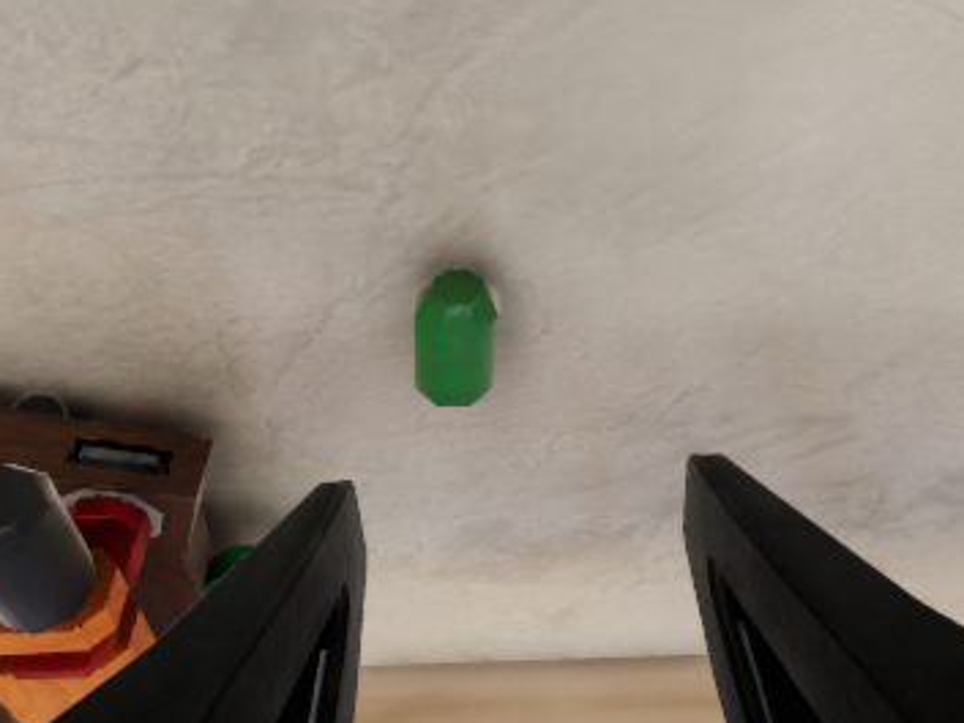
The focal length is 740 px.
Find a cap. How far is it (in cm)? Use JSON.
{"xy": [473, 320], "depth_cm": 14.4}
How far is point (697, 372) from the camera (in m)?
0.183
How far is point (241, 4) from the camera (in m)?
0.117
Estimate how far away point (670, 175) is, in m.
0.143
